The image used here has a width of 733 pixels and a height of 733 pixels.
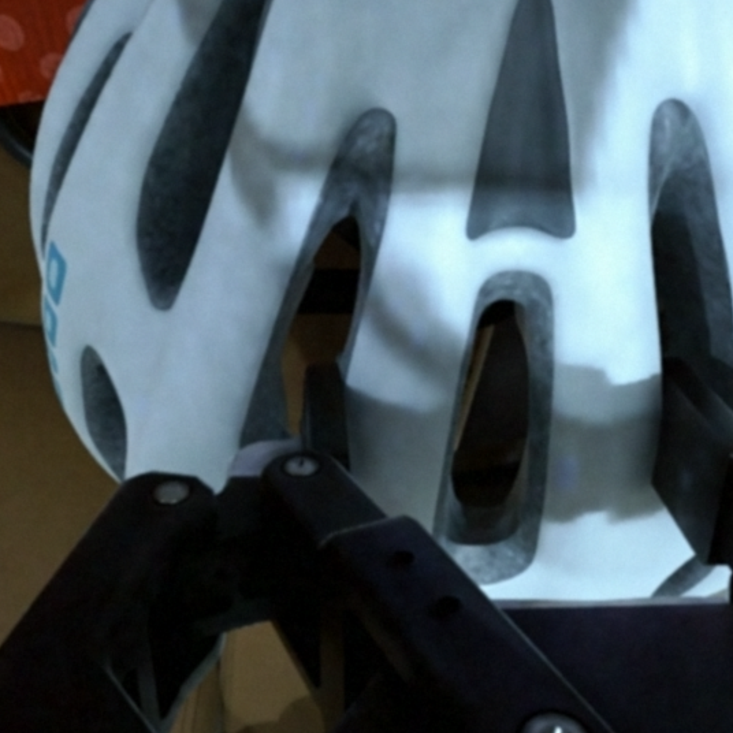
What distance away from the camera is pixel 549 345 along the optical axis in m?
0.150

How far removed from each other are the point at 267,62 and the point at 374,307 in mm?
43

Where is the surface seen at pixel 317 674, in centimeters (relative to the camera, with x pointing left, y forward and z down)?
(0.7, 11.5, 4.1)

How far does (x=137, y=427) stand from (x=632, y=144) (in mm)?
106

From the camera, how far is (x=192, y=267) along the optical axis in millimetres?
150

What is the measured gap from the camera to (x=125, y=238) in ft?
0.515

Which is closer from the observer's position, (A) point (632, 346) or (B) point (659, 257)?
(A) point (632, 346)

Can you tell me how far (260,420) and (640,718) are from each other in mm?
101

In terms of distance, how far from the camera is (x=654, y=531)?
175mm

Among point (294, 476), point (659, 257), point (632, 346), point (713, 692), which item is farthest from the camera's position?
point (659, 257)

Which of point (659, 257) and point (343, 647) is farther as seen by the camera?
point (659, 257)

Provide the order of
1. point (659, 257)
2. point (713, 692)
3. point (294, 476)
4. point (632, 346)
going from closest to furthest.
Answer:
1. point (713, 692)
2. point (294, 476)
3. point (632, 346)
4. point (659, 257)

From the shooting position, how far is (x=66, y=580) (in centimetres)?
9.7

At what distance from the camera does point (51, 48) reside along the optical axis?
46.0 cm

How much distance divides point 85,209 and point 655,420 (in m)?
0.112

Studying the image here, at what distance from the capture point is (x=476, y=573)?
0.610 feet

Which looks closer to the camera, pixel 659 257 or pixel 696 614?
pixel 696 614

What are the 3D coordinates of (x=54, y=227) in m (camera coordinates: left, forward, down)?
(0.064, 0.171, -0.029)

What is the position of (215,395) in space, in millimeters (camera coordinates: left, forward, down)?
(28, 156, 5)

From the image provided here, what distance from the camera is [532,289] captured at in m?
0.146

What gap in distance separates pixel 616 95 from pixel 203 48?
2.69 inches

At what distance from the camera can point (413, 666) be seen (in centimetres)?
8.2
